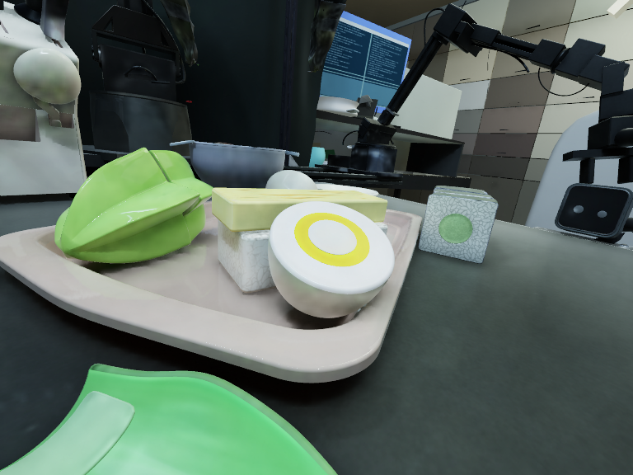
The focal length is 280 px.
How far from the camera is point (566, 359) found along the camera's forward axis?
0.289ft

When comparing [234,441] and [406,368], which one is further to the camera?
[406,368]

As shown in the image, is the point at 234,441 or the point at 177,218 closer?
the point at 234,441

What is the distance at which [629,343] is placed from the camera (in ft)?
0.33

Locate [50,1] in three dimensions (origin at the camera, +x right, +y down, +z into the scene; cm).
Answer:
(-16.9, -15.0, 18.0)

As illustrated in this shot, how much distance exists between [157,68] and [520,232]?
505 mm

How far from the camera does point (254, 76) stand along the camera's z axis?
0.65 metres

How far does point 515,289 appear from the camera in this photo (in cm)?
13.7

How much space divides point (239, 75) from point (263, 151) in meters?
0.42

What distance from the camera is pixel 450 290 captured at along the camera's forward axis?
12.9 centimetres

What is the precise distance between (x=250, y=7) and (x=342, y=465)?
2.531 ft

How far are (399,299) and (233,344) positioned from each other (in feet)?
0.25

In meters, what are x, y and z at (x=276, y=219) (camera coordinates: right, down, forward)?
(-0.012, -0.005, 0.087)

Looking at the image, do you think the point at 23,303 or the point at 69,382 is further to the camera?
the point at 23,303

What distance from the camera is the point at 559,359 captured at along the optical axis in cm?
8.7

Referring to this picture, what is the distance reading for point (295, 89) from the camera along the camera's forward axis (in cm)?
73.5

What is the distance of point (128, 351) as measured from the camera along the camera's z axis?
74mm
